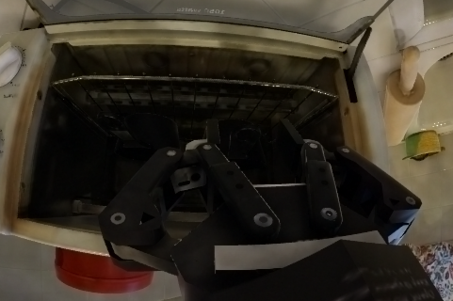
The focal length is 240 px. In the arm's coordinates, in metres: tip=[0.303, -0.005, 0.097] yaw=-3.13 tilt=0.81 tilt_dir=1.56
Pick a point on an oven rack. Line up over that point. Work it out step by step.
Oven rack: pixel (202, 79)
Going straight down, the gripper lands at: (242, 46)
Offset right in the picture ≈ -0.033 m
Offset up in the picture ≈ 0.000 m
Picture right, in the arm's axes = (cos(yaw), sin(yaw)) = (cos(-3.13), sin(-3.13)) = (-1.000, -0.012)
Picture up, in the arm's axes = (-sin(yaw), cos(yaw)) = (0.012, -1.000)
Move = offset right * picture right + offset up * picture up = -0.033 * (-1.000, -0.012) + 0.000 * (0.012, -1.000) = (0.033, 0.000) m
New position = tip + move = (0.303, -0.005) + (0.033, 0.000) = (0.336, -0.005) m
Distance to move = sqrt(0.033^2 + 0.000^2) = 0.033 m
Lined up before the move (within 0.02 m)? 0.033 >= 0.02, so no
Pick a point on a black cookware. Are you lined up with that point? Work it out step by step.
Black cookware: pixel (150, 129)
Going straight down, the gripper lands at: (242, 46)
Offset right in the picture ≈ -0.087 m
Offset up in the picture ≈ -0.076 m
Picture right, in the arm's axes = (cos(yaw), sin(yaw)) = (cos(-3.13), sin(-3.13)) = (-1.000, -0.012)
Picture up, in the arm's axes = (-sin(yaw), cos(yaw)) = (0.012, -1.000)
Move = offset right * picture right + offset up * picture up = -0.087 * (-1.000, -0.012) + (-0.076) * (0.012, -1.000) = (0.086, 0.077) m
New position = tip + move = (0.303, -0.005) + (0.086, 0.077) = (0.389, 0.072) m
Distance to move = sqrt(0.086^2 + 0.077^2) = 0.115 m
Lined up (within 0.02 m)? 0.115 >= 0.02, so no
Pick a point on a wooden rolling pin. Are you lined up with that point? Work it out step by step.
Wooden rolling pin: pixel (400, 90)
Going straight down, the gripper lands at: (242, 46)
Offset right in the picture ≈ 0.231 m
Offset up in the picture ≈ -0.056 m
Picture right, in the arm's axes = (cos(yaw), sin(yaw)) = (cos(-3.13), sin(-3.13)) = (-1.000, -0.012)
Picture up, in the arm's axes = (-sin(yaw), cos(yaw)) = (0.012, -1.000)
Move = offset right * picture right + offset up * picture up = 0.231 * (-1.000, -0.012) + (-0.056) * (0.012, -1.000) = (-0.232, 0.053) m
New position = tip + move = (0.303, -0.005) + (-0.232, 0.053) = (0.071, 0.048) m
Distance to move = sqrt((-0.232)^2 + 0.053^2) = 0.238 m
Lined up (within 0.02 m)? 0.238 >= 0.02, so no
